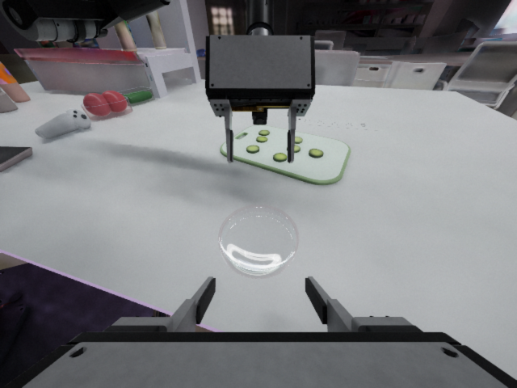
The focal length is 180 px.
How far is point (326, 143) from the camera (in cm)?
44.9
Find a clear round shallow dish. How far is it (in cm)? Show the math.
Location: (268, 244)
Edge pixels: (218, 241), (298, 241)
Span in the image = 298 − 218 = 80 px
Real span ≈ 10.1 cm
Distance from the camera = focal length × real span / span in the image = 180 × 10.1 / 80 = 22.7 cm
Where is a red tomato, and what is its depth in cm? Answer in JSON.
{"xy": [90, 100], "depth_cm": 57.4}
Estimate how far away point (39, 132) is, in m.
0.472
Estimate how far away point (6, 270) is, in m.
0.587
